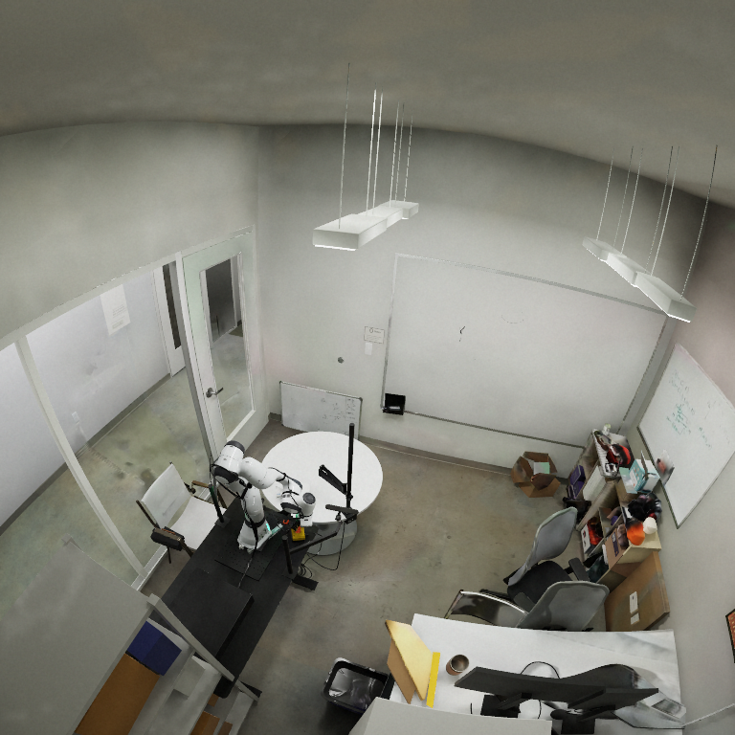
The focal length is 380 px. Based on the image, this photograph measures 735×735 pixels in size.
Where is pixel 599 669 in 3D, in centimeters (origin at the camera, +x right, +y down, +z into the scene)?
(127.5, 165.9, 132.7)

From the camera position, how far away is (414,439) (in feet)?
12.386

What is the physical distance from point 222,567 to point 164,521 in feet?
2.696

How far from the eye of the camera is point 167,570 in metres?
2.437

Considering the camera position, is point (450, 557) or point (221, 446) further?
point (221, 446)

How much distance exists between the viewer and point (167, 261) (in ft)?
7.015

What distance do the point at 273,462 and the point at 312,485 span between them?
1.217ft

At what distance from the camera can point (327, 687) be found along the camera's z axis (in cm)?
161.4

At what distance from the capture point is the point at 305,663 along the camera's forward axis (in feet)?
6.510

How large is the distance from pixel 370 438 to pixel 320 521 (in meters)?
1.692

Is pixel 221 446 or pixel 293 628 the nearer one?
pixel 293 628

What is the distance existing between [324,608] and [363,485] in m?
0.994

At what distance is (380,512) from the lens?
321.0 cm

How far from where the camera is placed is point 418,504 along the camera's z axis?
330.6 centimetres

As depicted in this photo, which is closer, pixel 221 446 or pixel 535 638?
pixel 535 638

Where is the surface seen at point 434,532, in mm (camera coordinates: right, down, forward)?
(577, 1432, 3040)

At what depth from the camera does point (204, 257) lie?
2504 mm
